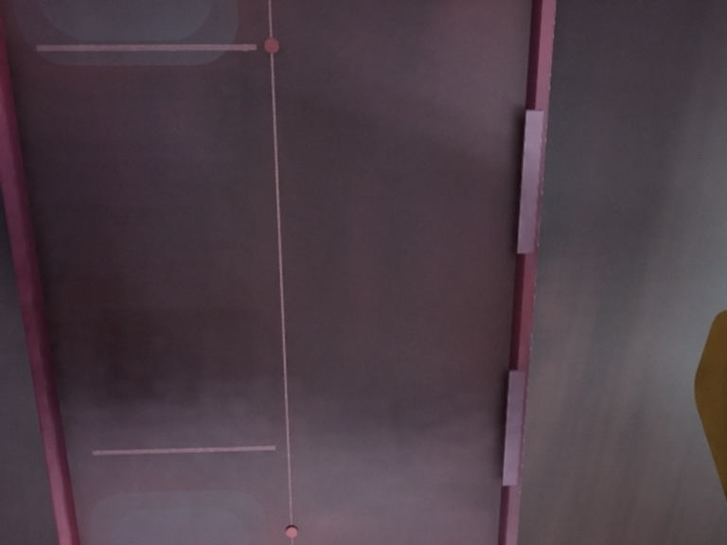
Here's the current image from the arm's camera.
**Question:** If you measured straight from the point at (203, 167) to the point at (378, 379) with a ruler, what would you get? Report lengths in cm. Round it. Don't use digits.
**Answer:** four centimetres

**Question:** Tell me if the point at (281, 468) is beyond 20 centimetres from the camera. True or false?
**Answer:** false

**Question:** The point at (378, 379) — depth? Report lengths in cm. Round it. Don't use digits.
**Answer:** ten centimetres

